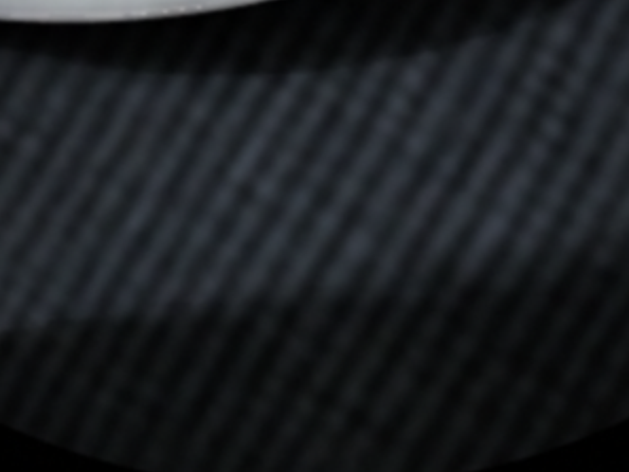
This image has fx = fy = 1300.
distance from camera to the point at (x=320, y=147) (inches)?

4 inches

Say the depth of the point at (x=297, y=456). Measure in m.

0.11 metres

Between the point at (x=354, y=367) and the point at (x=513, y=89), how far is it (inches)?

1 inch

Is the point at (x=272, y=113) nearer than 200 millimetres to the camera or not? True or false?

True

